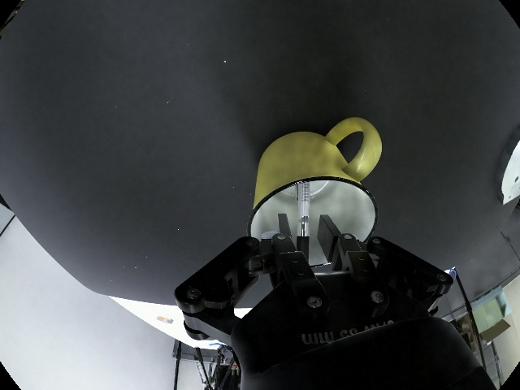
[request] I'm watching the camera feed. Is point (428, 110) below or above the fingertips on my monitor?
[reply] above
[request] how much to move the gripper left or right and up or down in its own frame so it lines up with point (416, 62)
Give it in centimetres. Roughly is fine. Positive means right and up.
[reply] (11, 15)
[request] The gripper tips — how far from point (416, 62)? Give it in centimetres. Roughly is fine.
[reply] 19
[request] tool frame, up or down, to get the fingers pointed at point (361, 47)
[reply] up
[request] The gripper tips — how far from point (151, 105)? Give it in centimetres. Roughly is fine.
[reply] 18
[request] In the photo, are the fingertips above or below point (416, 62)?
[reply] below
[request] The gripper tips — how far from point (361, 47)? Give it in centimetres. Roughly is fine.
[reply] 16
